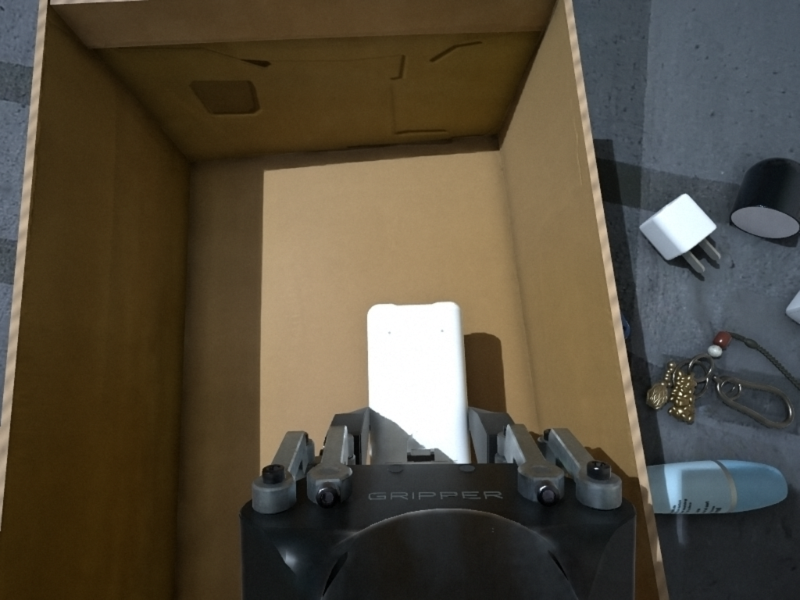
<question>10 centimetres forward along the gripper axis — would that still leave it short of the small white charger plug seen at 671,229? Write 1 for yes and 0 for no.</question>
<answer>0</answer>
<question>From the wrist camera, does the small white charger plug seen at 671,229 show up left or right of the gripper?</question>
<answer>The answer is right.</answer>
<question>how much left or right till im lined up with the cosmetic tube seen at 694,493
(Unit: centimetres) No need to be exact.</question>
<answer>Just about 14 centimetres right.</answer>
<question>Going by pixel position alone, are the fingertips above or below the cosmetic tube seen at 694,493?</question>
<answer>In the picture, the fingertips are above the cosmetic tube seen at 694,493.</answer>
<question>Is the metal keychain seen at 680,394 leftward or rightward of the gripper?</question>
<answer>Hmm, right.</answer>
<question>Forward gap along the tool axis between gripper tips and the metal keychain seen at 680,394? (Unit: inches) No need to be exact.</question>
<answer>2 inches from the fingertips.</answer>
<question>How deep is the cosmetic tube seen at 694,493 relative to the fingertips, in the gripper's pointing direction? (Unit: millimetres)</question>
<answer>Still 15 millimetres.</answer>
